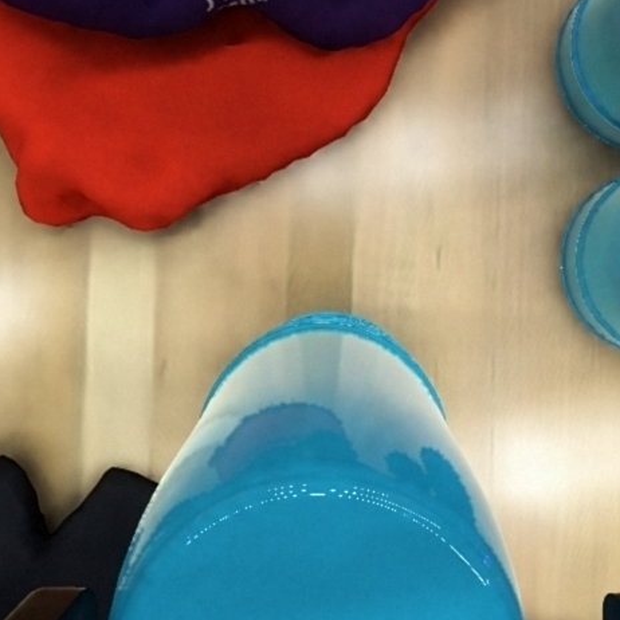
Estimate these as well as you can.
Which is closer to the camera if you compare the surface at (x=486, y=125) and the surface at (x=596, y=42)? surface at (x=596, y=42)
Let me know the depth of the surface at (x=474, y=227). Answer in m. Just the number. 0.237
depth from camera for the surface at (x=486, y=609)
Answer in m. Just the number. 0.072
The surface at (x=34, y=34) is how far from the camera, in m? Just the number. 0.208
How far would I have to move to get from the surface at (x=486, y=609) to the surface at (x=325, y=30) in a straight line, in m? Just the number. 0.188
